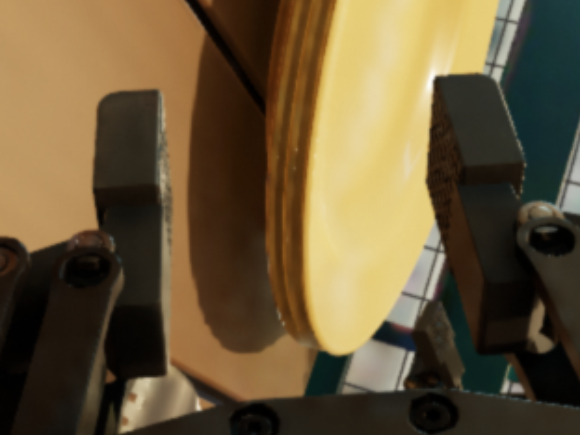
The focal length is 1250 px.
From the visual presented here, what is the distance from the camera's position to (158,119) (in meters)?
0.151

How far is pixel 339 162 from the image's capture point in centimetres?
42.8

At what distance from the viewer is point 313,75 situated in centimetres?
34.2

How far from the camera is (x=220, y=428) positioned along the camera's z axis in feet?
0.370

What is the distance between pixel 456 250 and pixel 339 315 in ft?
0.869

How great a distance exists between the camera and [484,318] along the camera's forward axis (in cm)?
13.9

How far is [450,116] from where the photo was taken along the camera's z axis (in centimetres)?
15.1

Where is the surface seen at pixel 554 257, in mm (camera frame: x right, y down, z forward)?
(28, 4, 133)

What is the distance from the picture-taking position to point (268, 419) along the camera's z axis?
0.116 metres

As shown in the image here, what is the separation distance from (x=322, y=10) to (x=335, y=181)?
112 mm

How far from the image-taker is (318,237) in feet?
1.207

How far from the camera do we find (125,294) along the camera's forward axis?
134 mm

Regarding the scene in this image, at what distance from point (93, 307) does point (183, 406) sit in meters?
0.238

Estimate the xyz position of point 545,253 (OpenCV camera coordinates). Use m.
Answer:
(0.028, 0.004, 0.138)

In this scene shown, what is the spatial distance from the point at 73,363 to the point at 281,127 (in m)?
0.212

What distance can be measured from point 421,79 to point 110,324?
0.375 metres

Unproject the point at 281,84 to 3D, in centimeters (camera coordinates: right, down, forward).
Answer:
(-0.2, -3.5, 32.5)
